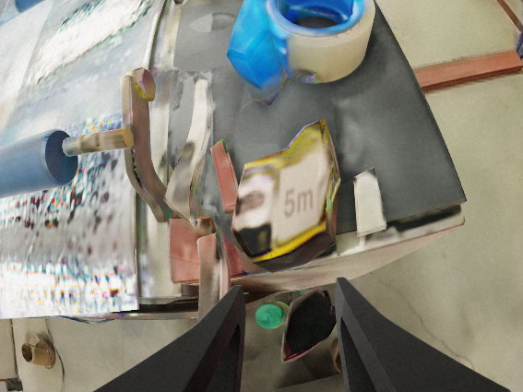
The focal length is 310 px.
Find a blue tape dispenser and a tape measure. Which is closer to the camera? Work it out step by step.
Blue tape dispenser: pixel (255, 41), depth ≈ 21.6 cm
Tape measure: pixel (303, 196), depth ≈ 18.3 cm
Compare the depths: 18.3 < 21.6
Closer to the camera: tape measure
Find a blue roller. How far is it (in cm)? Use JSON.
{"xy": [22, 172], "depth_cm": 13.1}
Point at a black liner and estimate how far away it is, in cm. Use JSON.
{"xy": [320, 323], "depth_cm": 61.2}
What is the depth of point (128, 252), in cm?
19.6
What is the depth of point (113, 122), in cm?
24.4
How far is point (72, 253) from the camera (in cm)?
19.6
